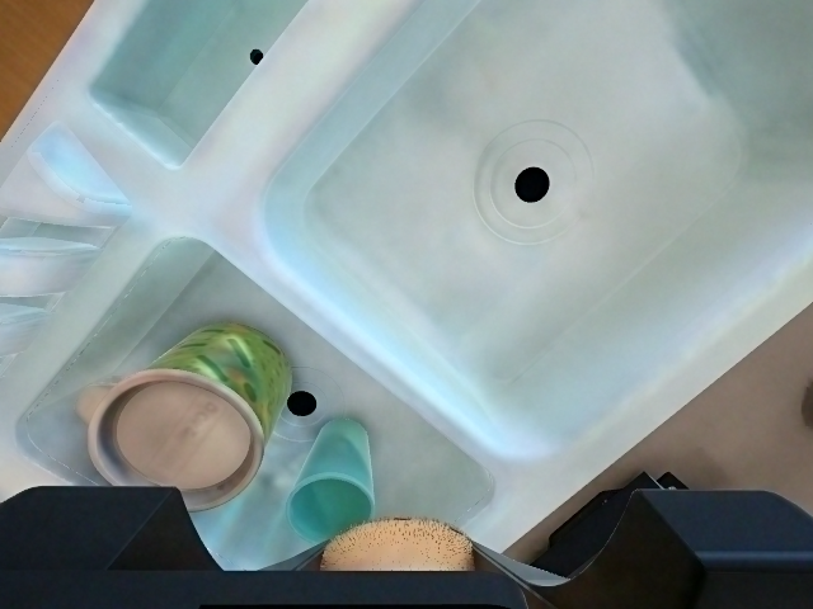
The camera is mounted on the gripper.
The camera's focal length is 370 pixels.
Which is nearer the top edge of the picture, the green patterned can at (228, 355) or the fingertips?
The green patterned can at (228, 355).
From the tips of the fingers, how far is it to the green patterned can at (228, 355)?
Approximately 4.1 in.
